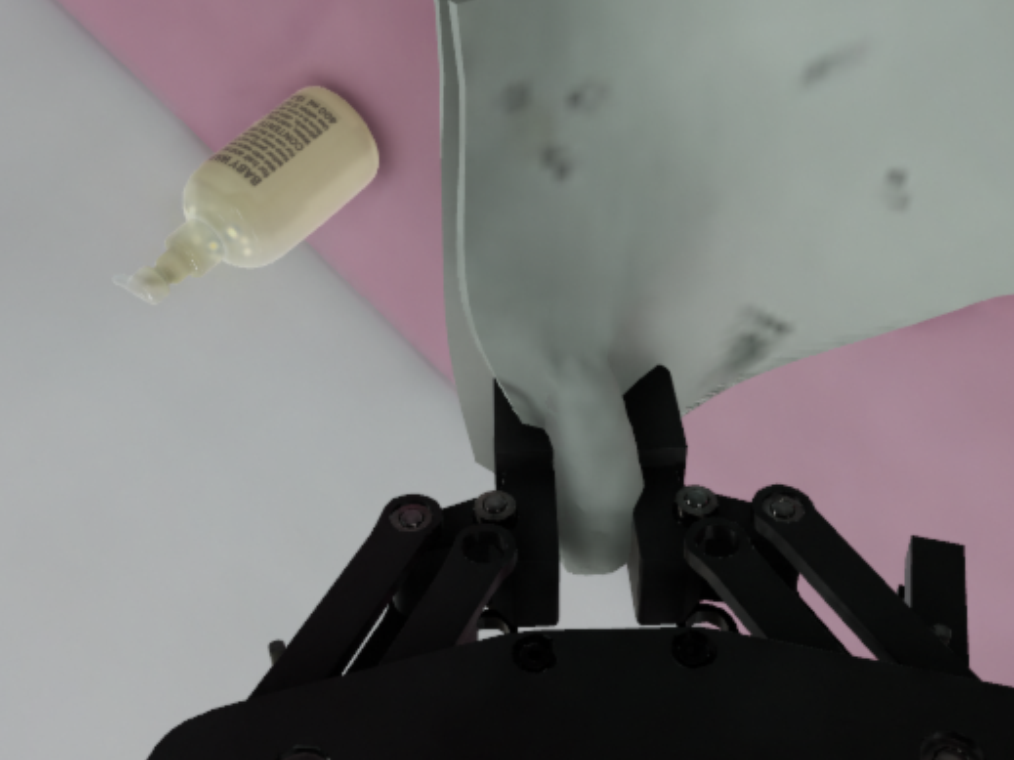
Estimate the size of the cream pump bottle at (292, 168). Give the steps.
True size: about 11.8 cm
Opposite edges: (213, 232), (359, 116)
Size in pixels = sqrt((359 - 213)^2 + (232 - 116)^2) = 186 px
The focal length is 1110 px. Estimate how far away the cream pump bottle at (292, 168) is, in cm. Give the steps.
Depth = focal length * true size / size in pixels = 1110 * 11.8 / 186 = 70.4 cm
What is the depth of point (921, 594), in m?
0.126
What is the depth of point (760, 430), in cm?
65.3
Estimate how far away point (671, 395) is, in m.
0.152
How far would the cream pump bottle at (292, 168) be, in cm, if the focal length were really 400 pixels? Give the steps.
Depth = focal length * true size / size in pixels = 400 * 11.8 / 186 = 25.4 cm
